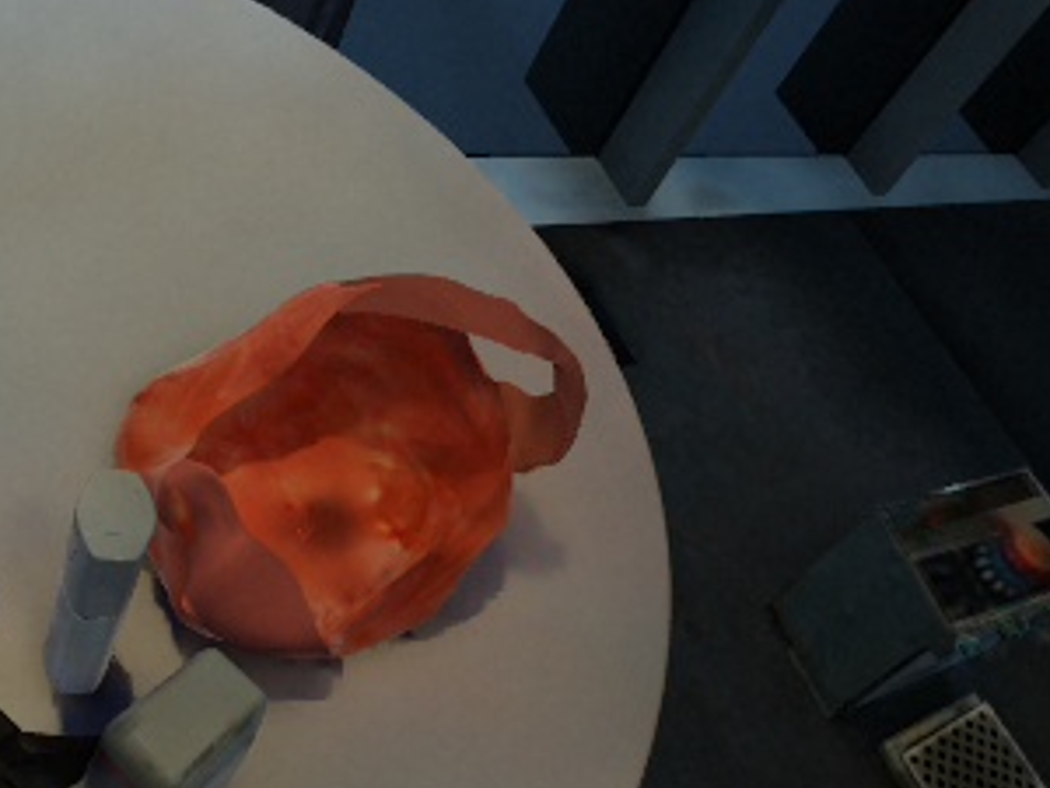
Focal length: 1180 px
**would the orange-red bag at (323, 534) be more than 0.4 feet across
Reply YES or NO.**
YES

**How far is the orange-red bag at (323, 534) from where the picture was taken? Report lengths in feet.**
2.2

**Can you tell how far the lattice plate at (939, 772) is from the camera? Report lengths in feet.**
7.4

